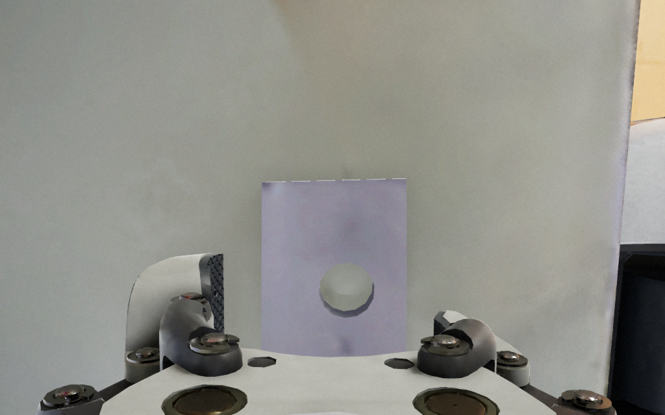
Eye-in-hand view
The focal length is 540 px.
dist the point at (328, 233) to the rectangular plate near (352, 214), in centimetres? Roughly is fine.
1 cm
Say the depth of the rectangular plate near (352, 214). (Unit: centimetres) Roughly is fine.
18 cm
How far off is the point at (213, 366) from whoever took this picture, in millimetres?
94 mm
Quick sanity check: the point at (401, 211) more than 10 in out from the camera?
no
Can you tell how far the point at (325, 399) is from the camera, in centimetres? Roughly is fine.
9 cm
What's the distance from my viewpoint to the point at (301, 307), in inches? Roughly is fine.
7 in
